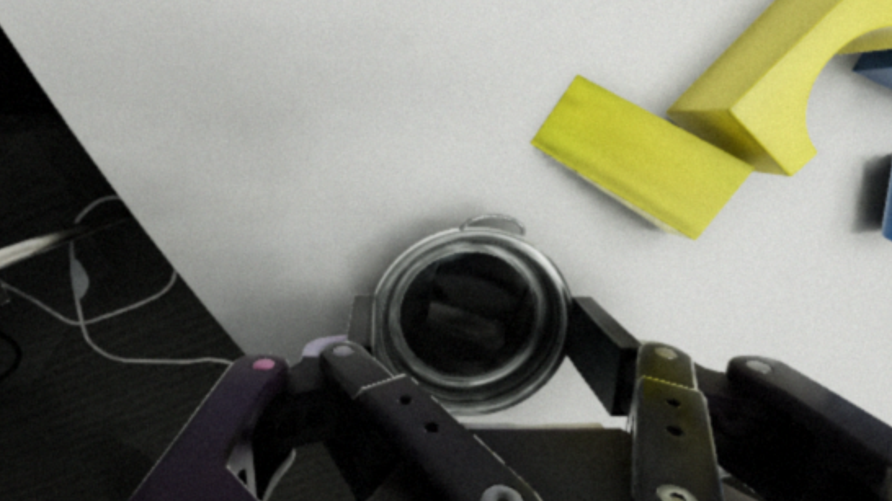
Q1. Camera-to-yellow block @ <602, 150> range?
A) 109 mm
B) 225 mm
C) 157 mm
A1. C) 157 mm

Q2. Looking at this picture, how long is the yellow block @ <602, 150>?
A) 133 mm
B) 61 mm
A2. B) 61 mm

